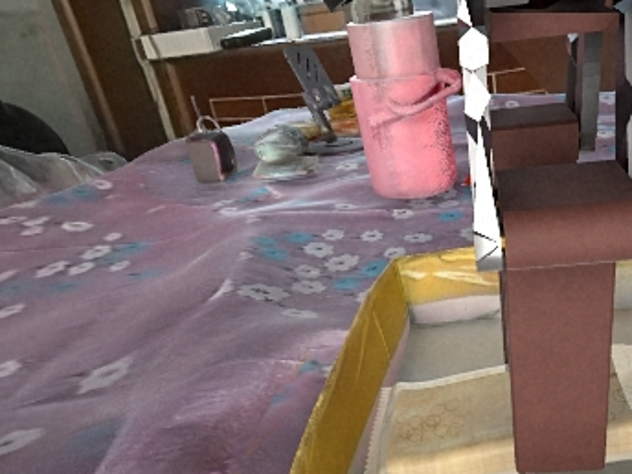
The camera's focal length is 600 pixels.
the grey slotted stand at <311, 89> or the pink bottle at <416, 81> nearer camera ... pink bottle
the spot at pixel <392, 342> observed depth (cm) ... 27.2
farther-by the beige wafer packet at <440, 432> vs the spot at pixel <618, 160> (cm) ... 4.7
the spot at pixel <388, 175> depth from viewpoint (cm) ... 52.3
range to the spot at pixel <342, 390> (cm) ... 20.7
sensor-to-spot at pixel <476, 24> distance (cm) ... 8.7
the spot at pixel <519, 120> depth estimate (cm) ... 14.7
